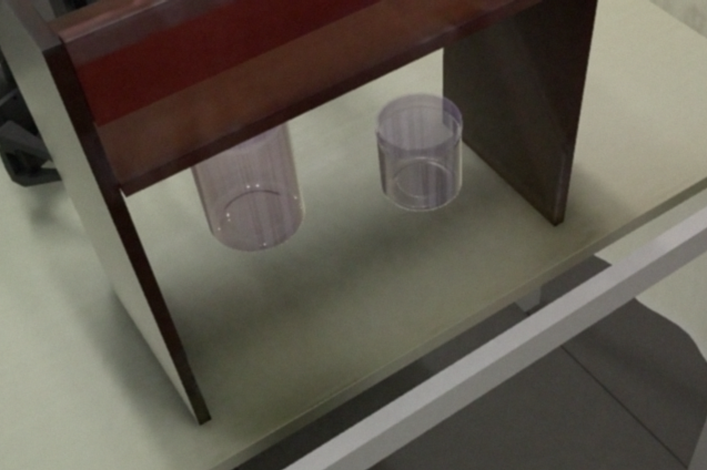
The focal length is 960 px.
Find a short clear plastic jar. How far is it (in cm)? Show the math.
Position in the image: (434, 160)
Edge pixels: (418, 92), (418, 211)
Apparent size = 211 - 92 = 119 px
Actual size ≈ 11.3 cm
Distance = focal length · actual size / apparent size = 960 · 11.3 / 119 = 91.2 cm
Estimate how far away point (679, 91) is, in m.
1.025
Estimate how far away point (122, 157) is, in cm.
59.5
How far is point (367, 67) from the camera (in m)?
0.635
